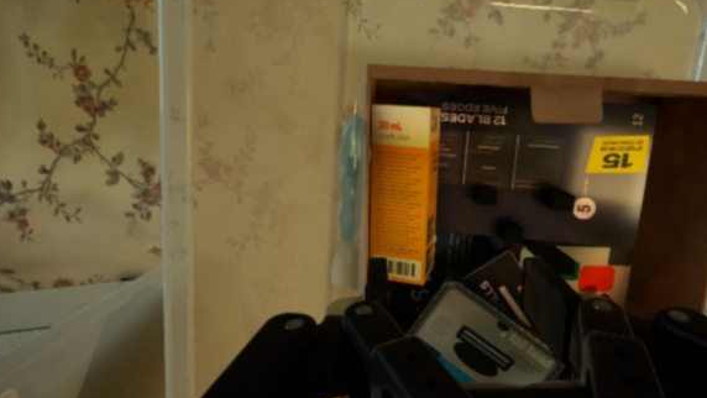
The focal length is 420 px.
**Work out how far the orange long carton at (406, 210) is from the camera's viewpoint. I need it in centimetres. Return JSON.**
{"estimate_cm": 30.6}

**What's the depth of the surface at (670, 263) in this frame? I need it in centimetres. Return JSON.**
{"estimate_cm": 34.4}

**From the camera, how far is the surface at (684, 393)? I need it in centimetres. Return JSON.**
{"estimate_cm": 10.7}

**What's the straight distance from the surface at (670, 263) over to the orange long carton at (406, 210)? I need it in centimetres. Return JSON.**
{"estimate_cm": 24.6}

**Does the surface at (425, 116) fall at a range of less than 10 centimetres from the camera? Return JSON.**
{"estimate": false}

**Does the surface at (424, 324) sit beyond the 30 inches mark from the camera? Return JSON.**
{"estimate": false}

